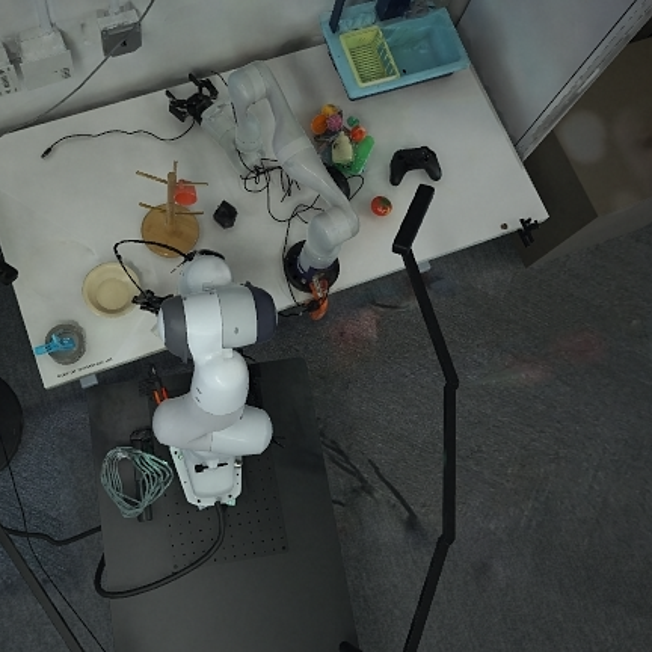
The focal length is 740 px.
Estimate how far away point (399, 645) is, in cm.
255.2
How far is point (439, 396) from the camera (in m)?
2.796
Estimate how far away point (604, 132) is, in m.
2.544
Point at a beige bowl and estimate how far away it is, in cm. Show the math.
Location: (118, 295)
Endpoints: (110, 262), (110, 318)
Apparent size = 318 - 262 = 56 px
Actual size ≈ 15.7 cm
Depth = focal length * actual size / apparent size = 740 * 15.7 / 56 = 207.5 cm
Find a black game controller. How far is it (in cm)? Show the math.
Location: (396, 174)
Endpoints: (389, 168), (438, 162)
Apparent size = sqrt((438 - 389)^2 + (168 - 162)^2) = 49 px
Actual size ≈ 14.7 cm
Depth = focal length * actual size / apparent size = 740 * 14.7 / 49 = 222.0 cm
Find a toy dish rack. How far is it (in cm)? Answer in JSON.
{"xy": [347, 46], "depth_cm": 224.2}
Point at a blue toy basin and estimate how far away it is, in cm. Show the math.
Location: (427, 38)
Endpoints: (329, 55), (452, 22)
Apparent size = sqrt((452 - 329)^2 + (55 - 22)^2) = 127 px
Actual size ≈ 40.0 cm
Depth = focal length * actual size / apparent size = 740 * 40.0 / 127 = 233.1 cm
